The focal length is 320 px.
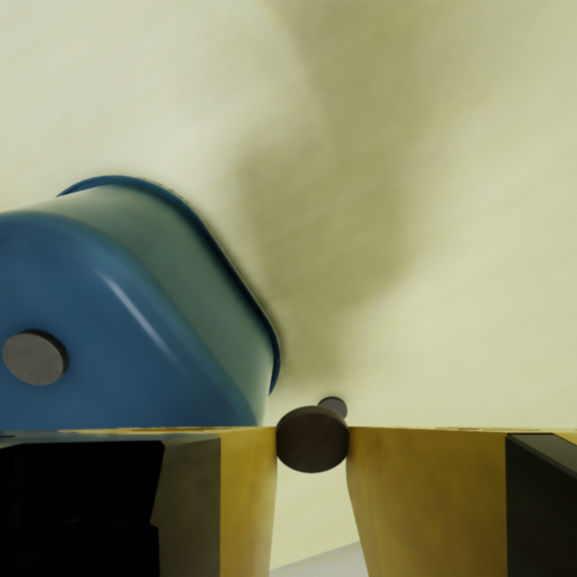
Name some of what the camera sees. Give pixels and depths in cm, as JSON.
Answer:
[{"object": "dark round disc", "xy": [319, 450], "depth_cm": 7.9}]

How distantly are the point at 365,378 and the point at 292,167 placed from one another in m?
0.128

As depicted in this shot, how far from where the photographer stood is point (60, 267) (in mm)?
95

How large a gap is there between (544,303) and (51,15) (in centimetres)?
27.7

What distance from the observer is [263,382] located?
0.145 meters

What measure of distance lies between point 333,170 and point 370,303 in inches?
2.88

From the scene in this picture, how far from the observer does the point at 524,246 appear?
0.543ft

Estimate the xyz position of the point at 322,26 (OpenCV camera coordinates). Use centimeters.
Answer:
(1.5, -11.3, 13.7)

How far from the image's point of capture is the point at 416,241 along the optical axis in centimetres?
16.6

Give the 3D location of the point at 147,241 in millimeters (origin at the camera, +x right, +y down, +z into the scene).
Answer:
(-51, -17, 114)

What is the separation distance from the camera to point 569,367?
18.8 cm

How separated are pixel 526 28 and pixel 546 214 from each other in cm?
8.3

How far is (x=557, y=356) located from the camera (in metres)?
0.186

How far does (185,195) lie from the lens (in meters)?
0.160

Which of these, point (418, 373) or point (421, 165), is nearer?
point (421, 165)

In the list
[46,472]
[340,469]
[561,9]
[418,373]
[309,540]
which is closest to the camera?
[46,472]

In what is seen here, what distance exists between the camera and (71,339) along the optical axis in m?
0.102

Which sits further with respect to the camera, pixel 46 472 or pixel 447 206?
pixel 447 206
